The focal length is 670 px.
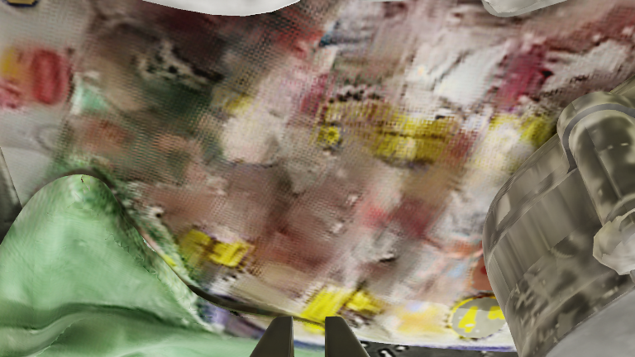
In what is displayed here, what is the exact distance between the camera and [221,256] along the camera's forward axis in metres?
0.23

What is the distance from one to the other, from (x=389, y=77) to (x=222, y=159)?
56 mm

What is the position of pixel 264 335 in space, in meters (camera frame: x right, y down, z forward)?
(-0.008, 0.024, 0.104)

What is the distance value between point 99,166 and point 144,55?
0.04 metres

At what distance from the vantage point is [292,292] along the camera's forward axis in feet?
0.77

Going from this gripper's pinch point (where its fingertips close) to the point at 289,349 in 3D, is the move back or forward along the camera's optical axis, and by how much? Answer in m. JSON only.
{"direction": "back", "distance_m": 0.019}

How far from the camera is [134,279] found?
223mm

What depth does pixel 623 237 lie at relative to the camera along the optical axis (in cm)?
13.8

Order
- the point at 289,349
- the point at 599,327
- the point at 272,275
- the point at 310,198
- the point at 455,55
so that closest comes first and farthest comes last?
the point at 289,349, the point at 599,327, the point at 455,55, the point at 310,198, the point at 272,275

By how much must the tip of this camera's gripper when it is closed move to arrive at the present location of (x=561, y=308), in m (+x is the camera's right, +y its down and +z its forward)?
(0.060, 0.003, 0.044)

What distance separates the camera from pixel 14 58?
0.18 m

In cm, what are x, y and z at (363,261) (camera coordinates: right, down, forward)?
(1.5, 2.7, 22.1)

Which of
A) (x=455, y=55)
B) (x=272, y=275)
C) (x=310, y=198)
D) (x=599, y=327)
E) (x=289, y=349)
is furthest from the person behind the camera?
(x=272, y=275)

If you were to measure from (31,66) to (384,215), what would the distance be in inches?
4.38

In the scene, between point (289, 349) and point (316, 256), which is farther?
point (316, 256)

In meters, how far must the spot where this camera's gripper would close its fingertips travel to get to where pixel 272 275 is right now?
0.11

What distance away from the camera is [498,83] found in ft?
0.61

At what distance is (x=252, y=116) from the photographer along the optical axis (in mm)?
193

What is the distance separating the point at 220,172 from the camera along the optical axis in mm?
206

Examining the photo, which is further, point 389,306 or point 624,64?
point 389,306

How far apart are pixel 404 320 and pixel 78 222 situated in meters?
0.11

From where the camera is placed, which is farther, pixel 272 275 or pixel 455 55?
pixel 272 275

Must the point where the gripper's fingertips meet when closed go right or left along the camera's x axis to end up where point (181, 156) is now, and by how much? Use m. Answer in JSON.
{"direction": "left", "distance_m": 0.040}

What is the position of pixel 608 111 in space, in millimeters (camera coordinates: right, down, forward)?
(70, -16, 161)

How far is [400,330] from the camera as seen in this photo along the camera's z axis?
24.0cm

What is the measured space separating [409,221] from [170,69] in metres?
0.09

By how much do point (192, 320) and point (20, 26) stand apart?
0.11 meters
